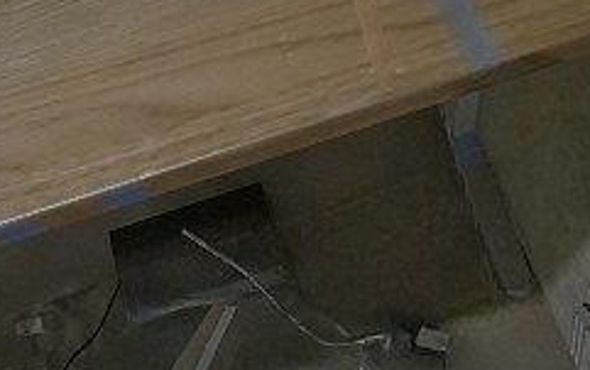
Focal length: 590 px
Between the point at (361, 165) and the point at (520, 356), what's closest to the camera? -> The point at (520, 356)
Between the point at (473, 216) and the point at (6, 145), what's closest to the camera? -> The point at (6, 145)
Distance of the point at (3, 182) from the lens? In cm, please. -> Approximately 39.3 centimeters
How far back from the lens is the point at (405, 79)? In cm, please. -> Approximately 36.6 centimeters
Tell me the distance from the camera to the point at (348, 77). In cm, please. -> Approximately 37.5 centimeters
